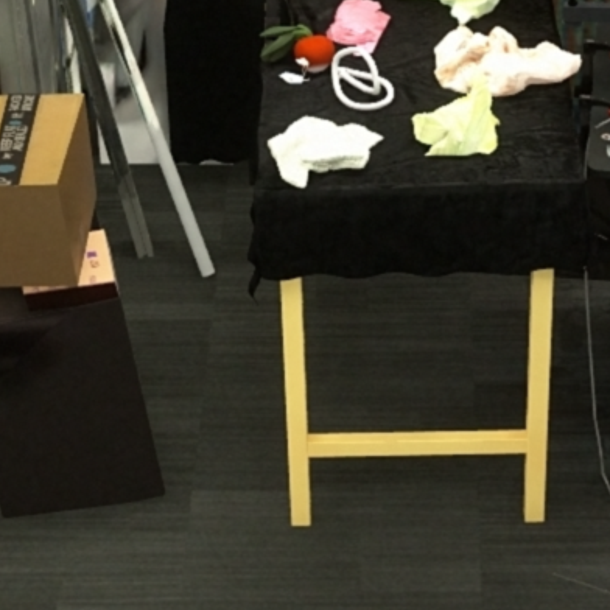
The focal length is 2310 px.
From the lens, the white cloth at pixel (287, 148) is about 4.33 m away.
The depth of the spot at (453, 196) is 4.29 m.
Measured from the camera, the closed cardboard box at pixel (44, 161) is 4.52 m away.
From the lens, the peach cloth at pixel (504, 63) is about 4.51 m away.
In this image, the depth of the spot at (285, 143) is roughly 4.33 m.
